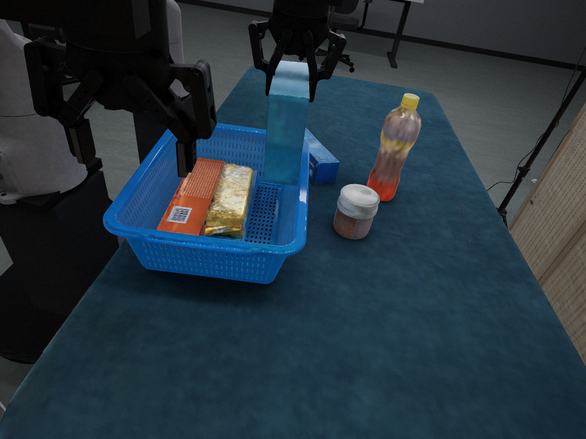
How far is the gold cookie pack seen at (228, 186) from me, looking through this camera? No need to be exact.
60 cm
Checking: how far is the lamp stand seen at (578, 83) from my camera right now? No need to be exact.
131 cm
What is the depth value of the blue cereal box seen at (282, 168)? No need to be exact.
55 cm
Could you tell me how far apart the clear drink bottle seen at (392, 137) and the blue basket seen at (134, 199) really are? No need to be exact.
46 cm
